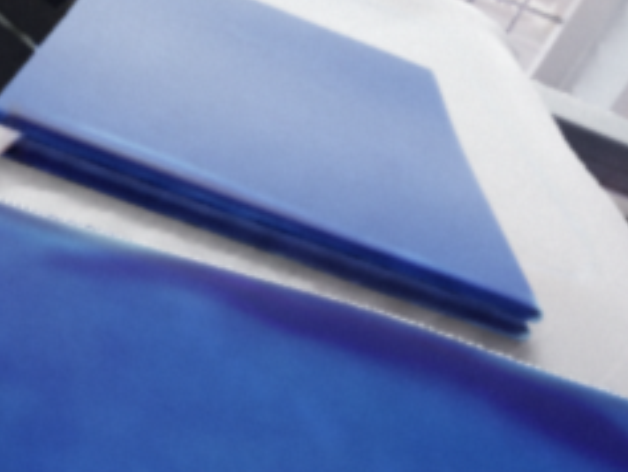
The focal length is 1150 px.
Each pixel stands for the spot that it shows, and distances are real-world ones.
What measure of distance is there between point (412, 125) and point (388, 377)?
0.264 meters

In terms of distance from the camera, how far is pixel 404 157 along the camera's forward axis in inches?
25.35

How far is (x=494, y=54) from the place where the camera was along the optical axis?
0.906m

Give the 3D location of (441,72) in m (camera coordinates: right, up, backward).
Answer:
(0.087, 0.114, -0.839)

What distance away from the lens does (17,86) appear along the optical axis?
1.658 ft

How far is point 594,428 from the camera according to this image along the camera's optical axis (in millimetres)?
487

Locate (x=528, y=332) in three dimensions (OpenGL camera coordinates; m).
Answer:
(0.098, -0.045, -0.558)

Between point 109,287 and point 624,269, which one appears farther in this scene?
point 624,269

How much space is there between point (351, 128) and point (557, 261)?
0.133m

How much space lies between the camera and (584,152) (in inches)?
41.90

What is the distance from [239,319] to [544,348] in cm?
18.8

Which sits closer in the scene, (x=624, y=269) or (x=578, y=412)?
(x=578, y=412)

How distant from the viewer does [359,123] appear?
2.157ft

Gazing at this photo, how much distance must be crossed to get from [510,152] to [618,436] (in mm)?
301

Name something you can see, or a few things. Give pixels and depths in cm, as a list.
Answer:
- folded blue towel (247, 141): 57.2 cm

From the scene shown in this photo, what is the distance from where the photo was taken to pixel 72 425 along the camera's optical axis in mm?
347

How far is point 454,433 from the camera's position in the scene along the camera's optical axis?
0.444 metres
